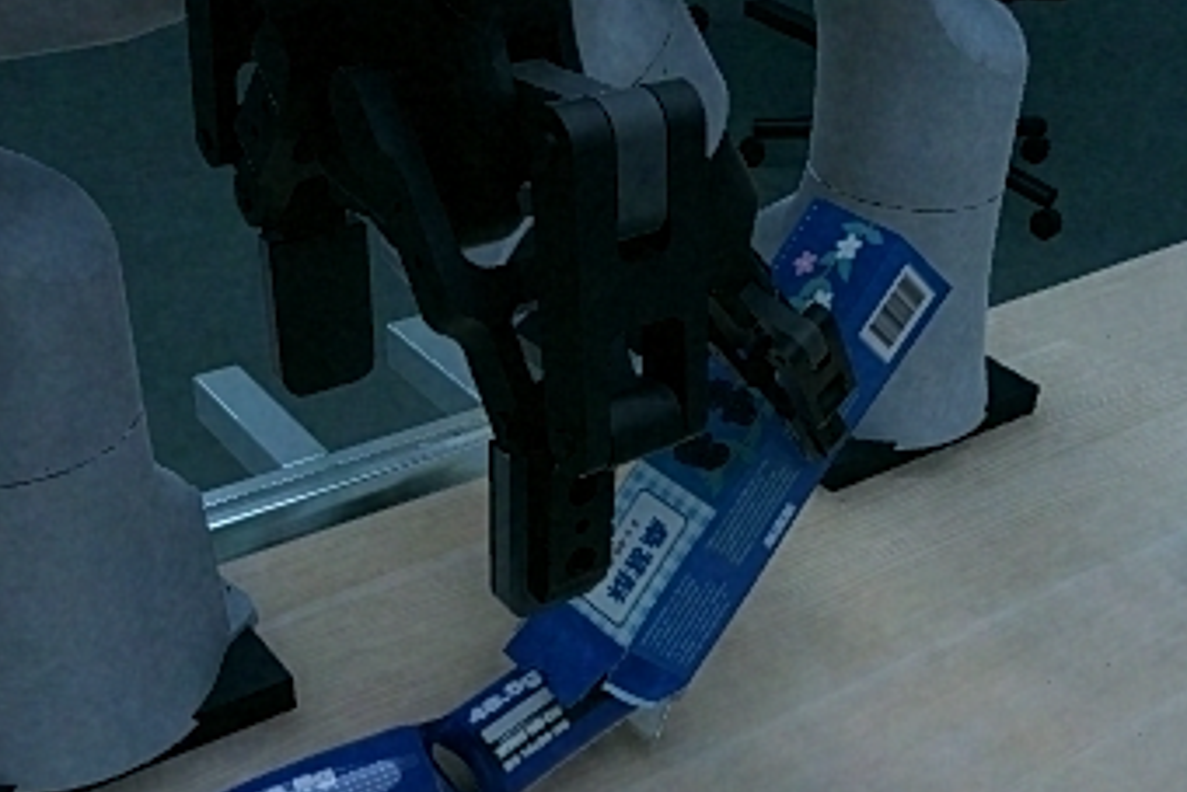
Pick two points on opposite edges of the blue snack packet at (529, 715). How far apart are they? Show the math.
Physical size ≈ 4.5 cm
Opposite edges: (502, 676), (563, 763)
Size in pixels = √((563 - 502)² + (763 - 676)²) = 106 px
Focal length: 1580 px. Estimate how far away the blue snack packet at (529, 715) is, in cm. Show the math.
Depth = focal length · physical size / size in pixels = 1580 · 4.5 / 106 = 67.1 cm
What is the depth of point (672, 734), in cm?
72.8
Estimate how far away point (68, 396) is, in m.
0.58
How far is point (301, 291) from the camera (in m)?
0.34
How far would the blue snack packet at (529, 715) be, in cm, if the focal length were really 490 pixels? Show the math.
Depth = focal length · physical size / size in pixels = 490 · 4.5 / 106 = 20.8 cm
